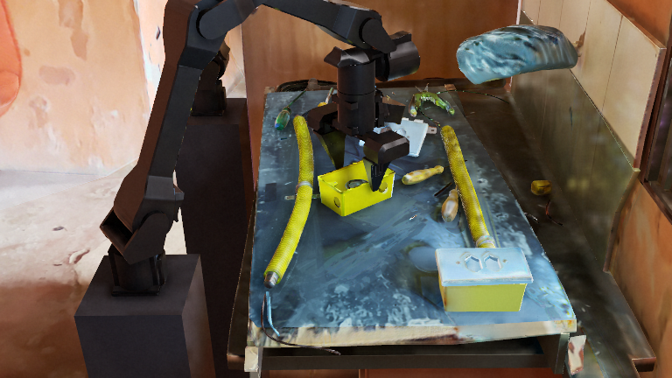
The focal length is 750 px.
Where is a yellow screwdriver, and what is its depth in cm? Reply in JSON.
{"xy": [437, 170], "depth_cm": 127.2}
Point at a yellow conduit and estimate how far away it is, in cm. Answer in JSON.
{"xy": [270, 280], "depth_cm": 98.5}
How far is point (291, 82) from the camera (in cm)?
184.1
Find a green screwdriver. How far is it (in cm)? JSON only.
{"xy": [285, 112], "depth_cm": 147.4}
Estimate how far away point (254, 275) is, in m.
1.034
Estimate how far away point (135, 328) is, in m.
0.976
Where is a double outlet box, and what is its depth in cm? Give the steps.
Location: (478, 280)
Edges: (439, 279), (532, 279)
Apparent size = 532 − 439 = 93 px
Actual size ≈ 11.4 cm
Depth = focal length × actual size ÷ apparent size = 750 × 11.4 ÷ 93 = 91.9 cm
